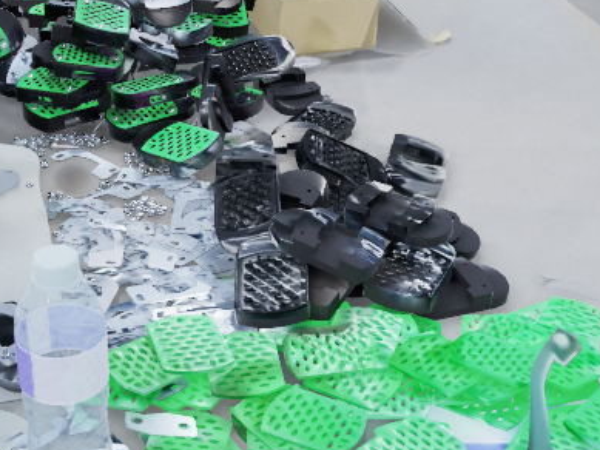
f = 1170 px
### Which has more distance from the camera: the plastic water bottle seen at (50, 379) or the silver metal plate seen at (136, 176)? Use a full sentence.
As for the silver metal plate seen at (136, 176) and the plastic water bottle seen at (50, 379), the farther away is the silver metal plate.

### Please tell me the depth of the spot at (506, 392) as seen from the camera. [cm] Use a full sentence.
The distance between the lens and the spot at (506, 392) is 95.7 centimetres.

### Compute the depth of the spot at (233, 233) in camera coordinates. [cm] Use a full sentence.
The distance between the lens and the spot at (233, 233) is 113.1 centimetres.

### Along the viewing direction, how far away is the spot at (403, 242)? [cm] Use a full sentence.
In this image, the depth of the spot at (403, 242) is roughly 111.2 centimetres.

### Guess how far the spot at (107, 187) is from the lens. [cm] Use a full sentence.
Measured from the camera, the spot at (107, 187) is 125.7 centimetres away.

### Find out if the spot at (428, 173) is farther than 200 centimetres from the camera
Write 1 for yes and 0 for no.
0

